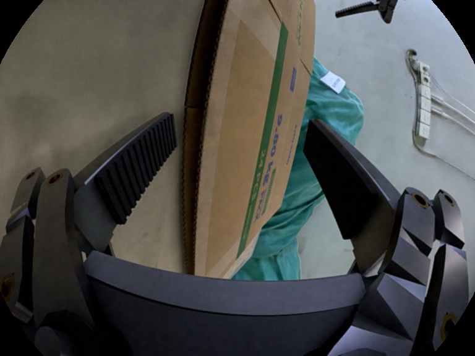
| the spot at (184, 170) depth value | 0.155 m |
| the brown cardboard box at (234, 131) vs the spot at (347, 11) nearest fingers | the brown cardboard box |
| camera-to-spot at (231, 195) distance | 0.219 m |
